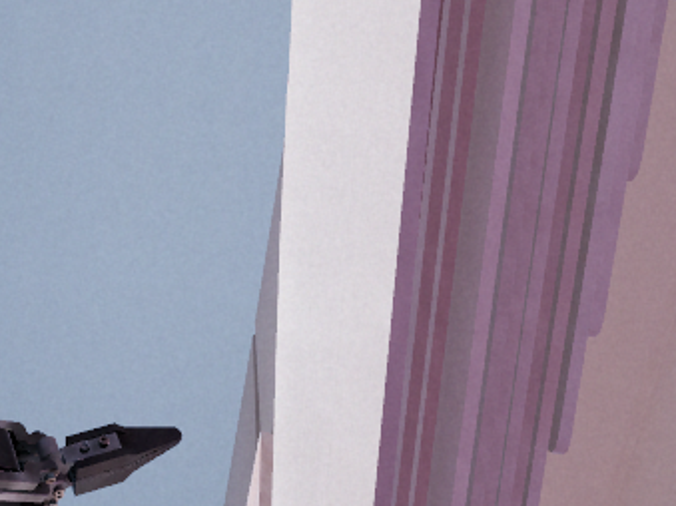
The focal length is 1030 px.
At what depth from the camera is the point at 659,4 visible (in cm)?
8.9

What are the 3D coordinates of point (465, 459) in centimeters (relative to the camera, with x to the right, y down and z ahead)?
(1.1, 1.8, 9.4)

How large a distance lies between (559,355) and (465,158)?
0.02 metres

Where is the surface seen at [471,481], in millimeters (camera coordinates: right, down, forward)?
(13, 22, 105)

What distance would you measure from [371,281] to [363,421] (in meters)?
0.01

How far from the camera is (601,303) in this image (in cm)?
9.8

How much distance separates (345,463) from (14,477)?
423 millimetres

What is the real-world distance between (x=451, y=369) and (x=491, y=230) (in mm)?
18

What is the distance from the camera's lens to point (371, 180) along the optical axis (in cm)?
8.7

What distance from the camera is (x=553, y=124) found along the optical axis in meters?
0.09

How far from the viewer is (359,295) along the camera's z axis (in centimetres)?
9.2

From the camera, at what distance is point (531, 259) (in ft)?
0.32

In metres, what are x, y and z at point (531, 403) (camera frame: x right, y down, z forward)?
(0.019, 0.014, 0.103)

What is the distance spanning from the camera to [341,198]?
118 millimetres

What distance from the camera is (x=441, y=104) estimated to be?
0.296 ft

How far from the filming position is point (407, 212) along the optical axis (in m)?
0.07
